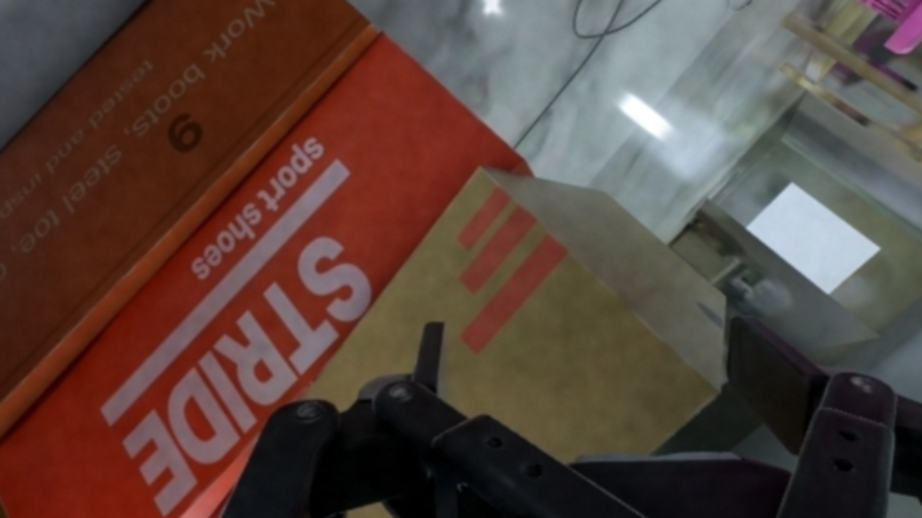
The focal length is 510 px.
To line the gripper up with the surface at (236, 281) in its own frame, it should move 15.6 cm to the left and 1.6 cm down.
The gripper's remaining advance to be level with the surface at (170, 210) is 10.2 cm.
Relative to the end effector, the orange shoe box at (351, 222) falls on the left.
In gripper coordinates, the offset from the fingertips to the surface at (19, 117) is 30.2 cm to the left, 6.3 cm up and 15.0 cm forward.
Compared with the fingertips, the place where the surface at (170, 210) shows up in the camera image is higher.
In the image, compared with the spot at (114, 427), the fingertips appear higher.
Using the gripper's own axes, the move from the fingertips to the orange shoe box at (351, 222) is 9.5 cm to the left, 1.5 cm up and 8.6 cm forward.
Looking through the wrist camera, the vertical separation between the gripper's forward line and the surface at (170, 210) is 1.8 cm up.
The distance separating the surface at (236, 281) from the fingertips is 18.1 cm.
